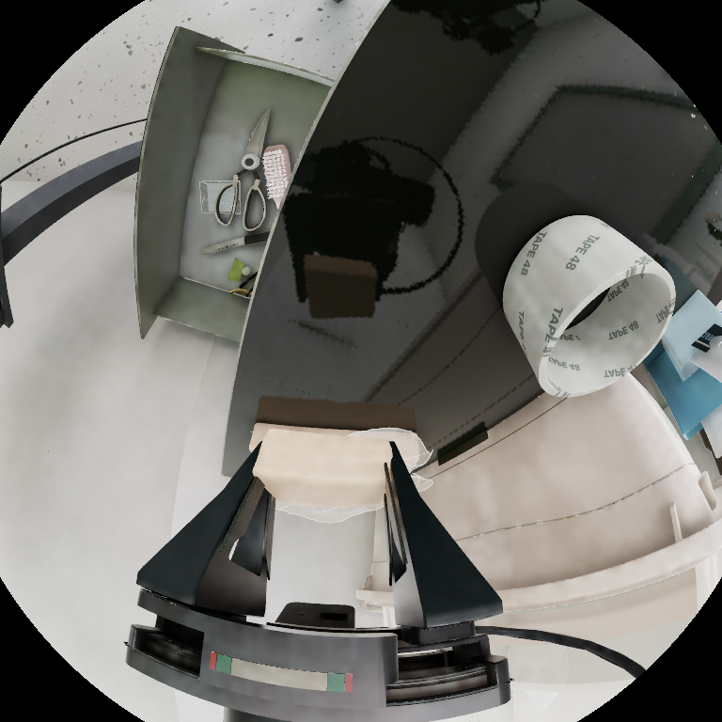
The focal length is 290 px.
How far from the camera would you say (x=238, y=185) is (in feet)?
1.061

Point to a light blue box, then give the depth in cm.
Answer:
(682, 323), 11.7 cm

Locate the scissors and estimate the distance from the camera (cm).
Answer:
[256, 135], 27.1 cm

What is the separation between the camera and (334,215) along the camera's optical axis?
10.1cm

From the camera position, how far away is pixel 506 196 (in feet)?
0.301

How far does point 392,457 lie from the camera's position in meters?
0.108

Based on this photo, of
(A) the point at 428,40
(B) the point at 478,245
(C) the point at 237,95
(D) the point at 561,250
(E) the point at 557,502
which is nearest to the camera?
(A) the point at 428,40

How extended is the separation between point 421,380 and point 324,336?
0.069 meters

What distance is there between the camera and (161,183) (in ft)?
0.780

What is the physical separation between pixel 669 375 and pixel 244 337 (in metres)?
0.332

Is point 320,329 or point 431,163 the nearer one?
point 431,163

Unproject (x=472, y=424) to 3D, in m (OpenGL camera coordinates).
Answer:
(0.093, -0.053, -0.227)

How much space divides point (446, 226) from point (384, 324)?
5.8cm

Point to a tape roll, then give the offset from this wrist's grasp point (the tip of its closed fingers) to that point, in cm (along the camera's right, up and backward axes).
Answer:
(583, 242), offset (9.8, 8.6, 4.3)

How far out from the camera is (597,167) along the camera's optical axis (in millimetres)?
73

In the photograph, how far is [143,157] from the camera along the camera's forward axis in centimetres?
17.6

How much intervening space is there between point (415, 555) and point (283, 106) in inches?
16.84

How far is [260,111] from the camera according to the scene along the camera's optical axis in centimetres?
25.4

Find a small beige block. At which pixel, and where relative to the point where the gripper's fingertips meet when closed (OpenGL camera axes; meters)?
[326, 476], offset (0.002, 0.000, 0.026)

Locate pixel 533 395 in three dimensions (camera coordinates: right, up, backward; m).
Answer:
(0.134, -0.027, -0.197)

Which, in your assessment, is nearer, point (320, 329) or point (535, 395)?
point (320, 329)
